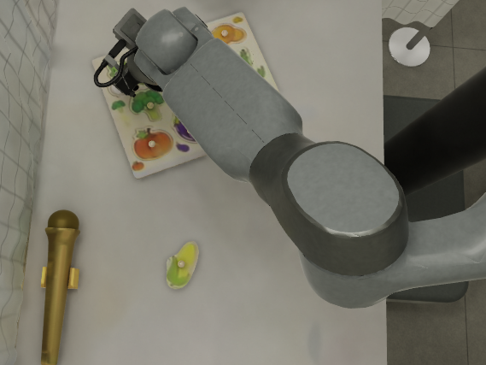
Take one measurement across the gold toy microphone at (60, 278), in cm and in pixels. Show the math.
Real size ≈ 22.6 cm
Opposite edges: (58, 355), (63, 209)
Size in pixels = √((63 - 58)² + (355 - 209)²) = 146 px
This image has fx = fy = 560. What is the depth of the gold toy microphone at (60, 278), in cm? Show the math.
Depth = focal length · real size / size in pixels = 560 · 22.6 / 146 = 86.7 cm
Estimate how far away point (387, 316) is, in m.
1.682
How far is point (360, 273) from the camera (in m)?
0.431
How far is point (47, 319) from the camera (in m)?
0.863
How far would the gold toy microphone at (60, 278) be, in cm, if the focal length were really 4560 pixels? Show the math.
Depth = focal length · real size / size in pixels = 4560 · 22.6 / 146 = 705.9 cm
